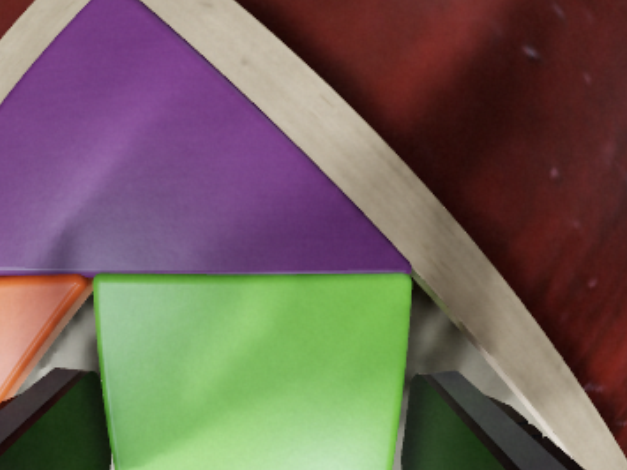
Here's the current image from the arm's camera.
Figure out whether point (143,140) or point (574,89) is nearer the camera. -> point (143,140)
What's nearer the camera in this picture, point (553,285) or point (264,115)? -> point (264,115)
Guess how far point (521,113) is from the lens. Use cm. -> 7.8
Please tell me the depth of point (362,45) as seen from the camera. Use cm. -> 7.4
